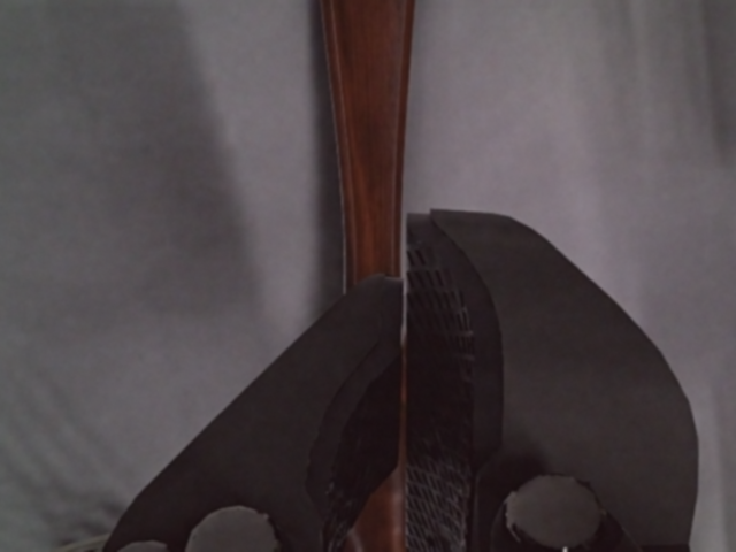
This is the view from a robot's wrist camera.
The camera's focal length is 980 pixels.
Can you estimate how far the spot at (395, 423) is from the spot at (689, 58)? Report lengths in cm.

10.2 cm

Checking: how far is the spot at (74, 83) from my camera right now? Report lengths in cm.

15.7 cm

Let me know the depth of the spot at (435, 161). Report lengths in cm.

17.9 cm

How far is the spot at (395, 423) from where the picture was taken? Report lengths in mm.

116 mm

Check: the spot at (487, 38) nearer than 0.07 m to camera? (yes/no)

no

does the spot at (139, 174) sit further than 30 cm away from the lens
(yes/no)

no

